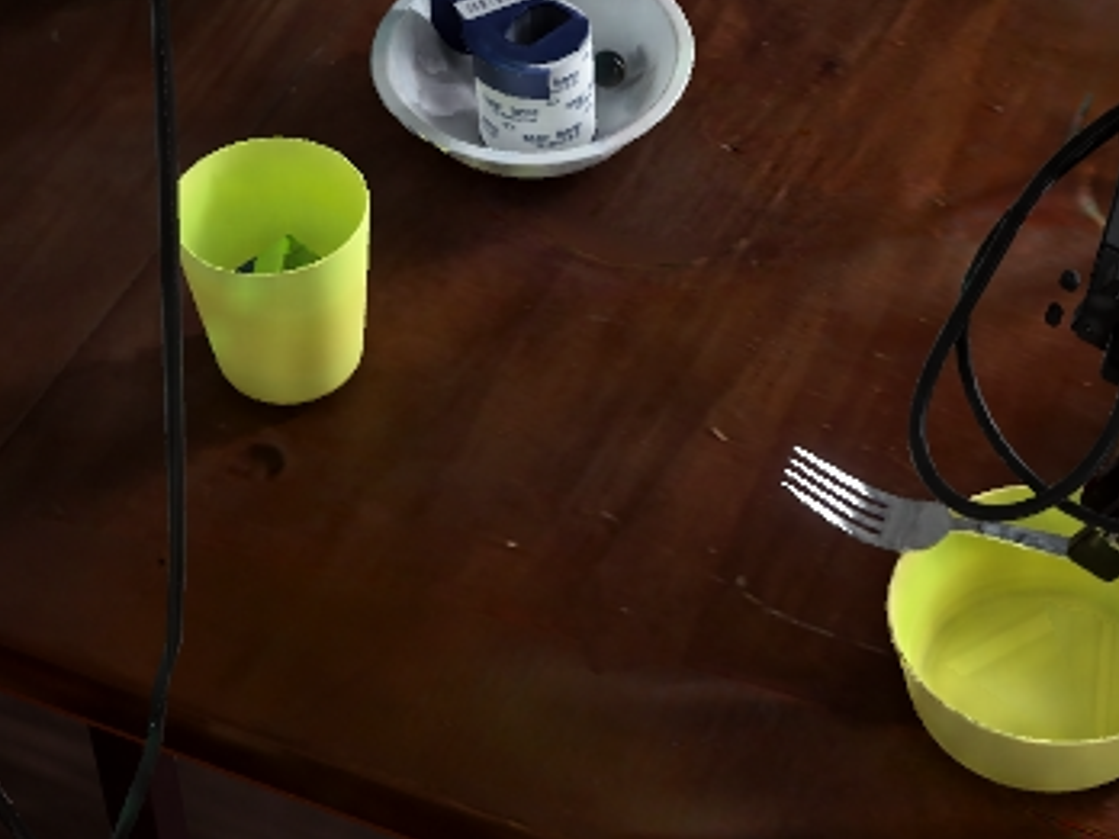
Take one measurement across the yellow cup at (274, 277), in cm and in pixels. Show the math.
Actual size: about 10.2 cm
Opposite edges: (274, 138), (274, 401)
Apparent size = 401 - 138 = 263 px
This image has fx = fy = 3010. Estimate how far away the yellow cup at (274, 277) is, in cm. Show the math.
Depth = focal length * actual size / apparent size = 3010 * 10.2 / 263 = 116.7 cm
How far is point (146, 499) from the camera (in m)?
1.17
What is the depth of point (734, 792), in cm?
108.2
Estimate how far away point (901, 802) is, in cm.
108.0
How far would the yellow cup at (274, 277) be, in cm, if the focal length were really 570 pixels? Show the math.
Depth = focal length * actual size / apparent size = 570 * 10.2 / 263 = 22.1 cm
